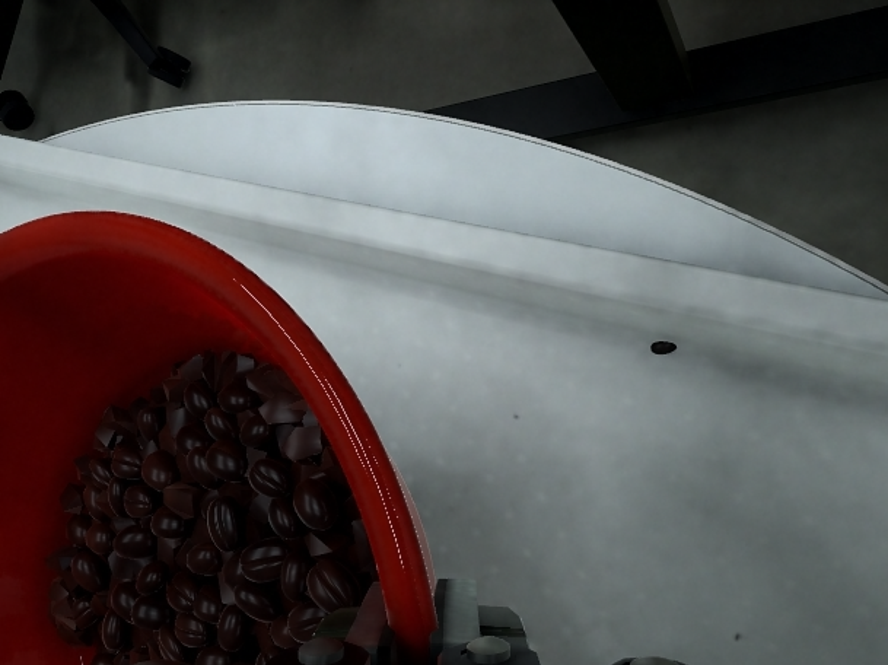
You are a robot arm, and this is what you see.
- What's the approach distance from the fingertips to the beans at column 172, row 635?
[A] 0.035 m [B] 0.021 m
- [A] 0.035 m
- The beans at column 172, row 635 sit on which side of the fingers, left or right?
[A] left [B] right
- [A] left
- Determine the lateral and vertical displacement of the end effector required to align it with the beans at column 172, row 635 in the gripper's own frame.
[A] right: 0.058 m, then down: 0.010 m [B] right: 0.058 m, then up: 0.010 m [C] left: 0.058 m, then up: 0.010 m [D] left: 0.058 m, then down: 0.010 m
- [D] left: 0.058 m, then down: 0.010 m
